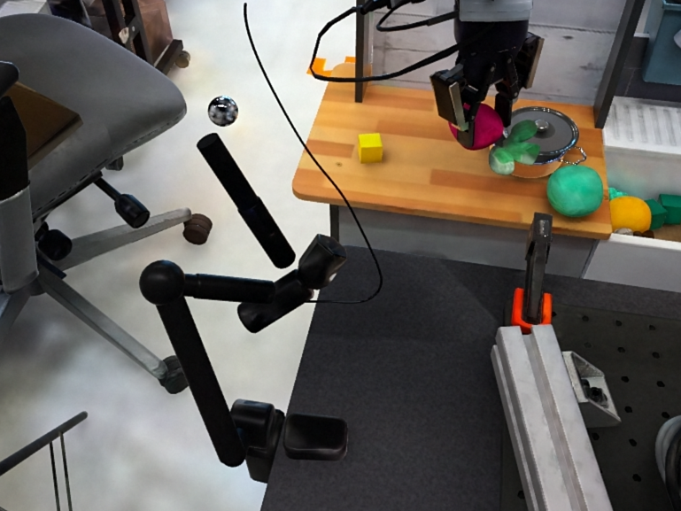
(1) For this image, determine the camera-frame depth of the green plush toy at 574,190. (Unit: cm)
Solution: ~77.5 cm
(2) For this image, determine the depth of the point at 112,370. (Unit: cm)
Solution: ~134.7 cm
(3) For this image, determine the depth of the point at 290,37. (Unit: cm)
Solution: ~213.0 cm
